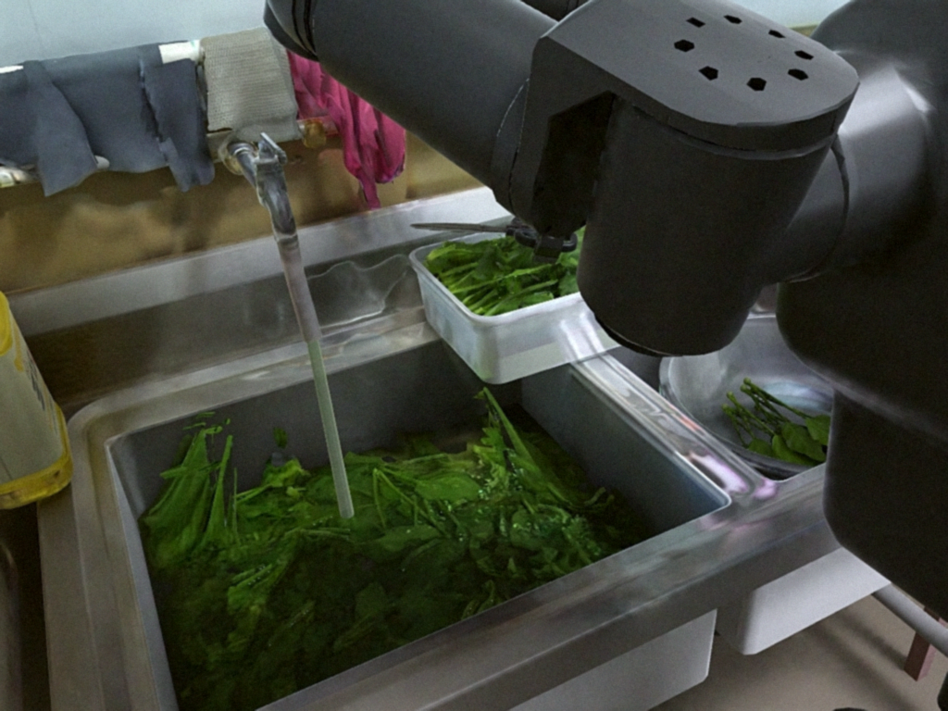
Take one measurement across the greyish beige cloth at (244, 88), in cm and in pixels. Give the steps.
Actual span ≈ 9.3 cm
Edge pixels: (207, 95), (293, 80)
Span in pixels = sqrt((293 - 207)^2 + (95 - 80)^2) = 87 px
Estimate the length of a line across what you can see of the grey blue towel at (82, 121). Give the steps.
Actual span ≈ 11.2 cm
Edge pixels: (72, 54), (91, 174)
Span in pixels = sqrt((91 - 72)^2 + (174 - 54)^2) = 121 px
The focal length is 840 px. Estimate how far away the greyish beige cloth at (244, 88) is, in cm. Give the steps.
Distance = focal length * actual span / span in pixels = 840 * 9.3 / 87 = 89.8 cm
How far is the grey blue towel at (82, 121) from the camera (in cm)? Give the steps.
Distance = focal length * actual span / span in pixels = 840 * 11.2 / 121 = 77.8 cm
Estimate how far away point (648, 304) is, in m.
0.363
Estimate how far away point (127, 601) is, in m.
0.705
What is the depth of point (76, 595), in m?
0.698
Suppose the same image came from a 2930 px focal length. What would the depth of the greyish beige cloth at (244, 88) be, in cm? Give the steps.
Distance = focal length * actual span / span in pixels = 2930 * 9.3 / 87 = 313.2 cm
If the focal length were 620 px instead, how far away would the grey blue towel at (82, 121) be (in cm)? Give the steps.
Distance = focal length * actual span / span in pixels = 620 * 11.2 / 121 = 57.4 cm
